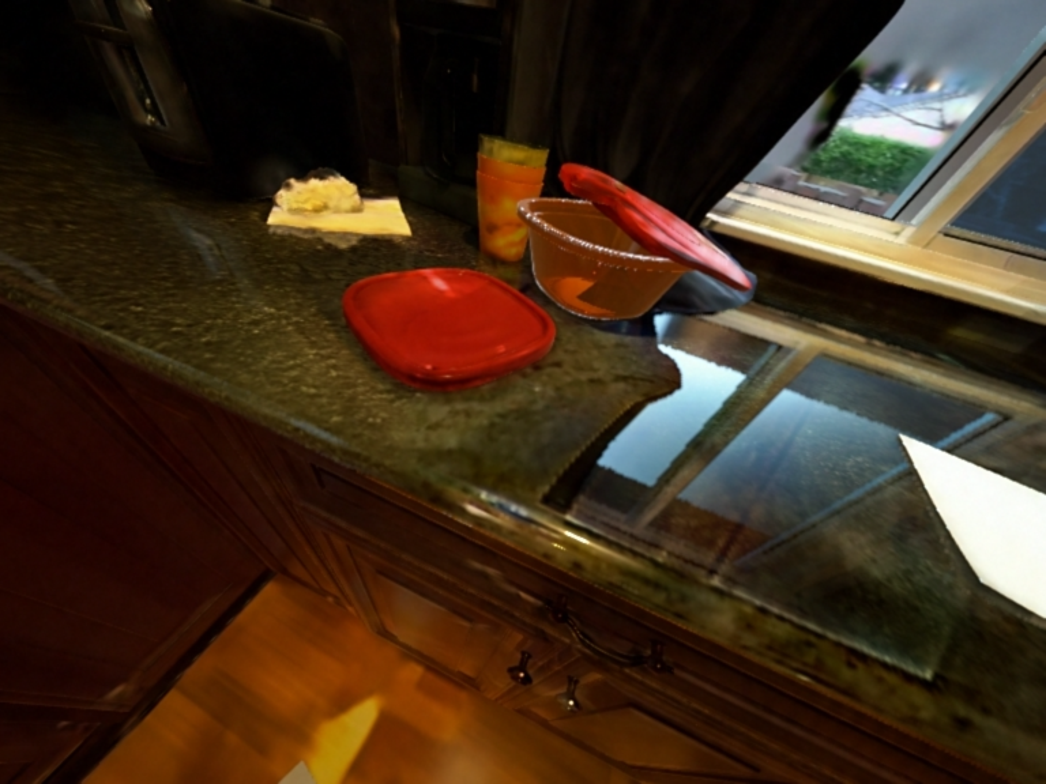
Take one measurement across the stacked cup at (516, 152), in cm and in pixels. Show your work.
Real span ≈ 7.2 cm
Opposite edges: (479, 144), (546, 159)
Apparent span = √((546 − 479)² + (159 − 144)²) = 69 px
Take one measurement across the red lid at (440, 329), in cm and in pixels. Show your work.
Real span ≈ 16.0 cm
Opposite edges: (355, 336), (551, 320)
Apparent span = √((551 − 355)² + (336 − 320)²) = 197 px
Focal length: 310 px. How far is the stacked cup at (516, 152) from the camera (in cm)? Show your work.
Depth = focal length × real span / apparent span = 310 × 7.2 / 69 = 32.3 cm
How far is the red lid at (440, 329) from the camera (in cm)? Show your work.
Depth = focal length × real span / apparent span = 310 × 16.0 / 197 = 25.2 cm
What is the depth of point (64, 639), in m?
0.457
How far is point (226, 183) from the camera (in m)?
0.378
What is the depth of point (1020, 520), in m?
0.223
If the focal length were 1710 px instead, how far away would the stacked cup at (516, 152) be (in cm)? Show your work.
Depth = focal length × real span / apparent span = 1710 × 7.2 / 69 = 178.4 cm
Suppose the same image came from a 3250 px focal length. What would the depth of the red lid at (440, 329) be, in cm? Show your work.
Depth = focal length × real span / apparent span = 3250 × 16.0 / 197 = 264.0 cm
